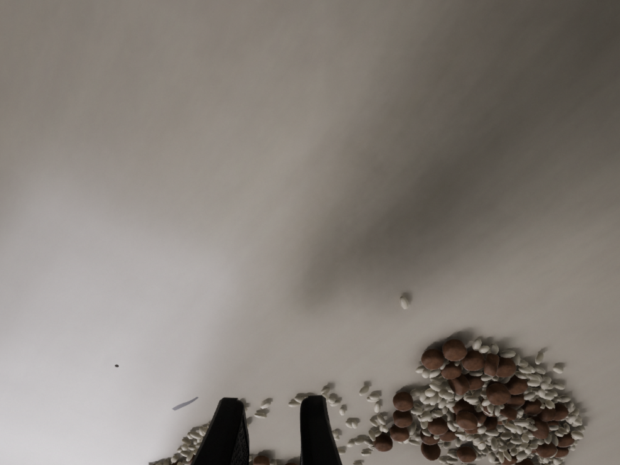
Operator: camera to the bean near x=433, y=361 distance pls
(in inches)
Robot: 5.2 in
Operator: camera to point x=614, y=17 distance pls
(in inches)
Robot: 3.2 in
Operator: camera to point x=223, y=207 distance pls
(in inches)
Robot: 4.1 in
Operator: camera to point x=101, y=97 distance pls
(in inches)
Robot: 3.5 in
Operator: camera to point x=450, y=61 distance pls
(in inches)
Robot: 3.4 in
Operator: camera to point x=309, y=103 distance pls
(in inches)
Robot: 3.6 in
